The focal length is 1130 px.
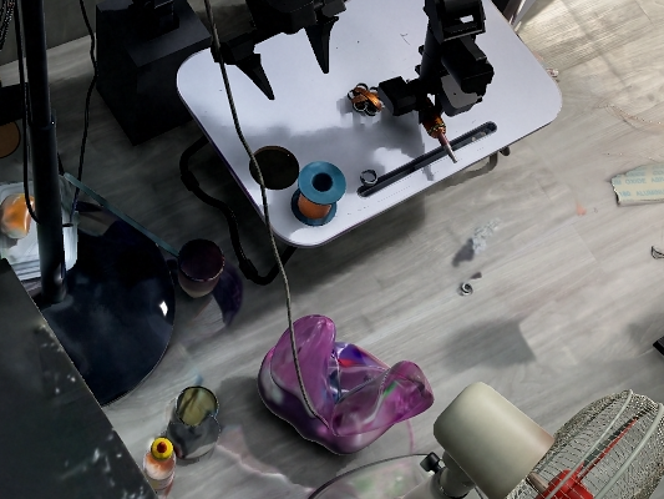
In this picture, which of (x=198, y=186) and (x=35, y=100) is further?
(x=198, y=186)

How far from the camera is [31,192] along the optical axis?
189.4cm

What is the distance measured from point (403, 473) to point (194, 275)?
491 millimetres

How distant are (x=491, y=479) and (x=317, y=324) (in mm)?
551

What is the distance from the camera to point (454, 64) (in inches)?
65.88

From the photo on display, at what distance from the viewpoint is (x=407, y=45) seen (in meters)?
1.969

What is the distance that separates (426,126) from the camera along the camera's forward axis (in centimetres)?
185.4

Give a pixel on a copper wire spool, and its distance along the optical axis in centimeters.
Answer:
[319,186], 177.1 centimeters

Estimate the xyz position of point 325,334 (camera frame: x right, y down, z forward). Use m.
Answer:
(-0.010, 0.138, 1.838)

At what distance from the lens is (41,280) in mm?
1801

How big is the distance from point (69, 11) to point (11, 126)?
24.1 cm

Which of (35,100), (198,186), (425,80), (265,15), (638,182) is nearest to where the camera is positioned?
(35,100)

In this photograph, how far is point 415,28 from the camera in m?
1.988

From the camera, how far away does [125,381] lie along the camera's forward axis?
73.10 inches

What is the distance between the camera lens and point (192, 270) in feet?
6.423

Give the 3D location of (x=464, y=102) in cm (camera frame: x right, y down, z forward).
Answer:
(20.3, -22.5, 174.4)

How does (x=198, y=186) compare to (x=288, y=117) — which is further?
(x=198, y=186)

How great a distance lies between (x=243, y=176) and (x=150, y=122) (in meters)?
0.323

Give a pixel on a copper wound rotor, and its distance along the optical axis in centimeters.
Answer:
(431, 116), 185.0 centimeters
